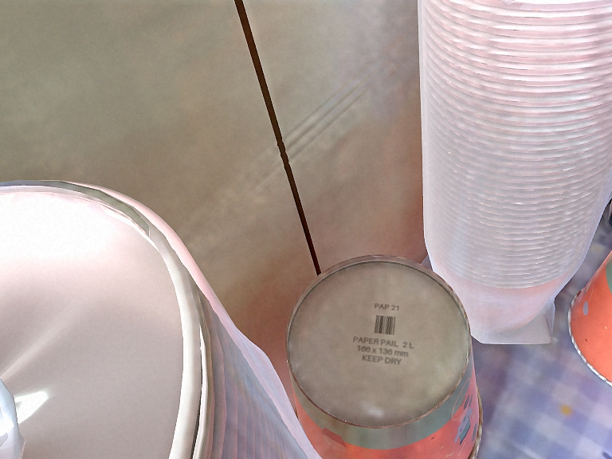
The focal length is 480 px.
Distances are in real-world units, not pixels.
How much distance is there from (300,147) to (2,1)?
0.20 m

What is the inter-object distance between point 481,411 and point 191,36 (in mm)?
369

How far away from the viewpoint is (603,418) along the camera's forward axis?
48.2cm

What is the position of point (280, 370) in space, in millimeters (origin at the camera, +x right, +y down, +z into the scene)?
(-24, 138, 473)

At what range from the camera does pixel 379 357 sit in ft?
1.07

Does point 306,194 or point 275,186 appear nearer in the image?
point 275,186

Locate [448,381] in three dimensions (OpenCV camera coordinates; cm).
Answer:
(9.3, 9.9, 30.8)

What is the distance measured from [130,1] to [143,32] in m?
0.01

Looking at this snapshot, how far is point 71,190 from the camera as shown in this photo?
0.504 ft

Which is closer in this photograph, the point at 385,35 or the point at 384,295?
the point at 384,295

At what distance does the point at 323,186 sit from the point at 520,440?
0.34 m

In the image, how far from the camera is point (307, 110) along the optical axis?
349mm

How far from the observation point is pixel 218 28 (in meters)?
0.27

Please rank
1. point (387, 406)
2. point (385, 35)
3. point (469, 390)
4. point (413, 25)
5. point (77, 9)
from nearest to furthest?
1. point (77, 9)
2. point (387, 406)
3. point (469, 390)
4. point (385, 35)
5. point (413, 25)

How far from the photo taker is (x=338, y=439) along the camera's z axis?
0.32m

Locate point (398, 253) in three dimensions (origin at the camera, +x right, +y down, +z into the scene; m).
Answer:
(0.115, 0.030, 0.590)

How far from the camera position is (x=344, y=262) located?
14.60 inches

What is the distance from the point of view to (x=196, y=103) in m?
0.27

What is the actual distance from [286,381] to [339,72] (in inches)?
12.04

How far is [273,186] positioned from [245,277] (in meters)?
0.07

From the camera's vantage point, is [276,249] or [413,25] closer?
[276,249]

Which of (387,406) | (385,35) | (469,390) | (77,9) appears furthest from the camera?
(385,35)

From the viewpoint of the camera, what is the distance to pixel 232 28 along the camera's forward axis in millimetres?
272
